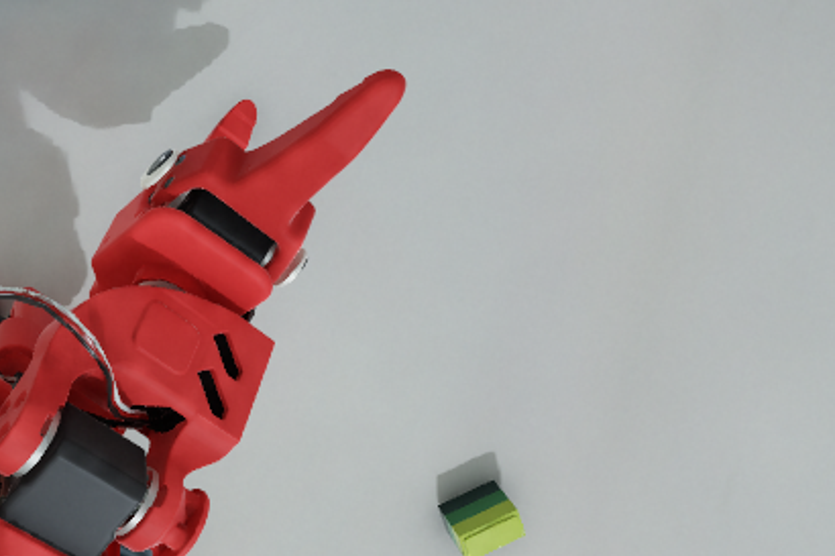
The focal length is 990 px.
Question: Width across the green toy brick seen at 473,520, please.
[A] 2.0 inches
[B] 1.4 inches
Answer: B

